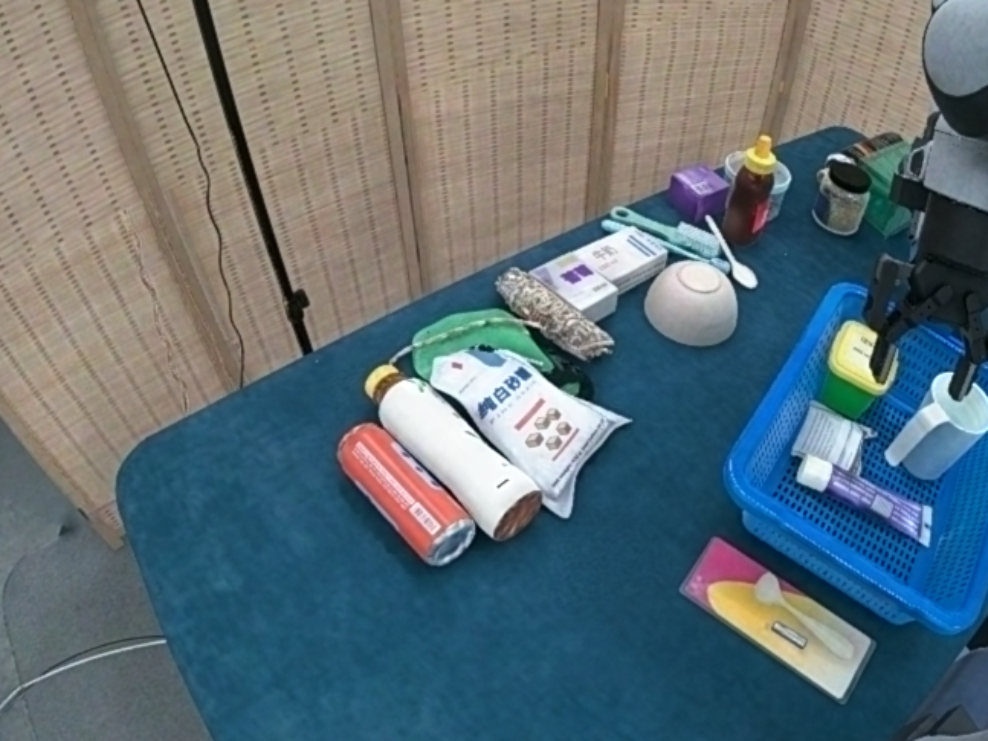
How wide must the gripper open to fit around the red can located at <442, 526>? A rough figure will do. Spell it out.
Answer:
Six centimetres
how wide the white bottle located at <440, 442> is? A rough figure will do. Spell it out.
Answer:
Six centimetres
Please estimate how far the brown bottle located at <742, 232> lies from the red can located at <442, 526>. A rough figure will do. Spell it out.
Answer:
Fifty-nine centimetres
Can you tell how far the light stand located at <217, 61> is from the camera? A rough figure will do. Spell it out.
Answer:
Sixty-six centimetres
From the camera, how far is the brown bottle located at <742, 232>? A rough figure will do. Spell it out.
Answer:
Eighty-four centimetres
